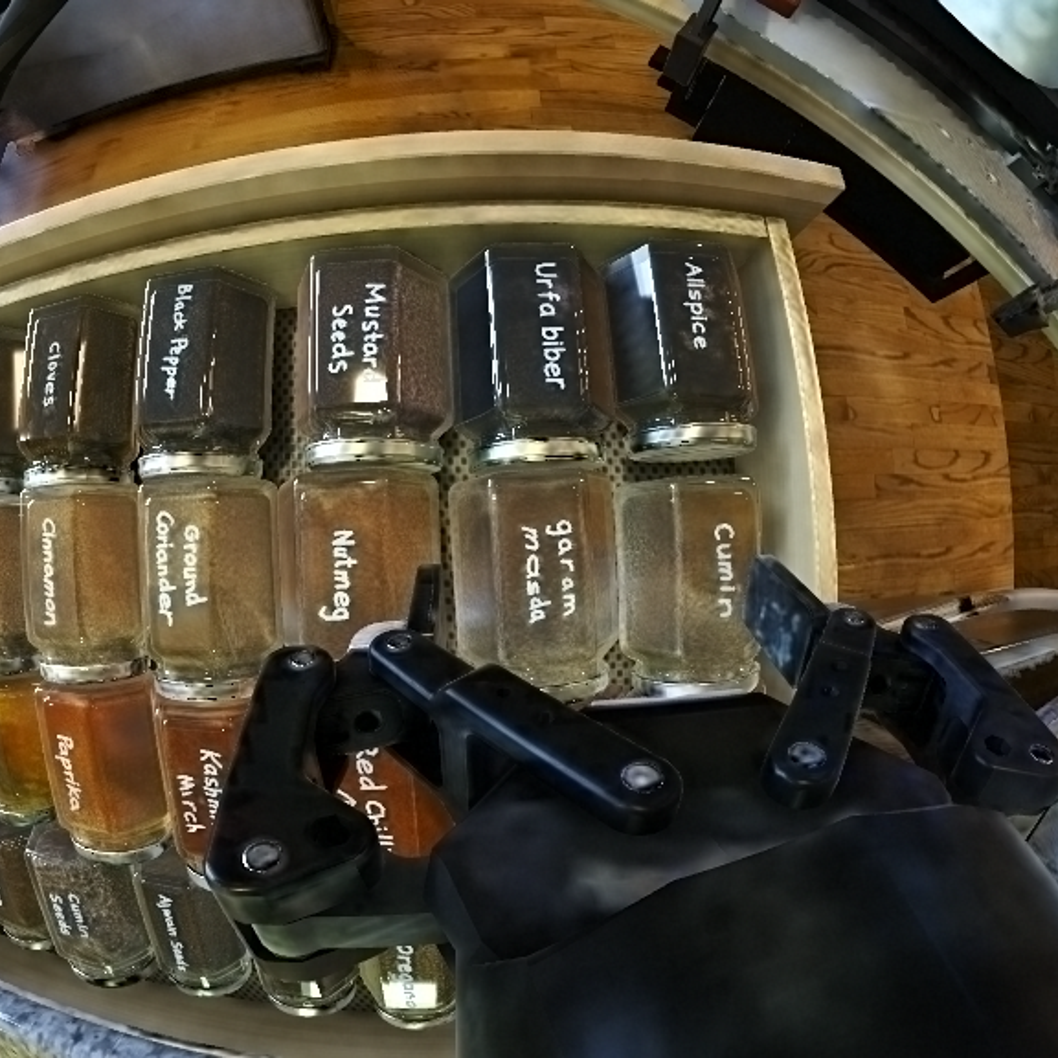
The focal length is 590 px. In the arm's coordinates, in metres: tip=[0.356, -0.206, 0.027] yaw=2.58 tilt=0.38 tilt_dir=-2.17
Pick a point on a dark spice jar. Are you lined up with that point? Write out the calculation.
Dark spice jar: at (513, 331)
Going straight down, the gripper lands at: (562, 562)
Offset right in the image ≈ -0.017 m
Offset up in the image ≈ 0.097 m
Image right, in the arm's axes = (cos(yaw), sin(yaw)) = (cos(2.58), sin(2.58)) = (-0.846, 0.533)
Image up, in the arm's axes = (-sin(yaw), cos(yaw)) = (-0.533, -0.846)
Move = offset right * image right + offset up * image up = -0.017 * (-0.846, 0.533) + 0.097 * (-0.533, -0.846) = (-0.037, -0.091) m
Target = tip + move = (0.356, -0.206) + (-0.037, -0.091) = (0.319, -0.297) m
Length of the move = sqrt((-0.037)^2 + (-0.091)^2) = 0.098 m
Lined up (within 0.02 m)? 0.098 >= 0.02, so no
